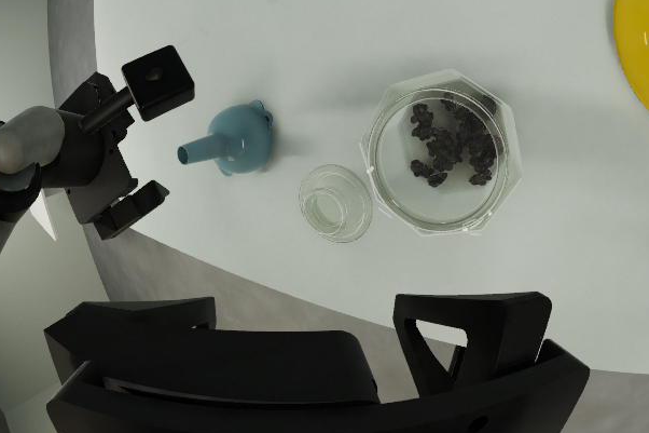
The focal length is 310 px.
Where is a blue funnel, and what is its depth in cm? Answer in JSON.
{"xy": [250, 148], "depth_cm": 39.4}
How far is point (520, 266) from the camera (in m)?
0.263
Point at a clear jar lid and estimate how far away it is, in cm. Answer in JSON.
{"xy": [341, 202], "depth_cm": 32.5}
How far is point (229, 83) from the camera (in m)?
0.426
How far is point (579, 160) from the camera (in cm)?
20.0
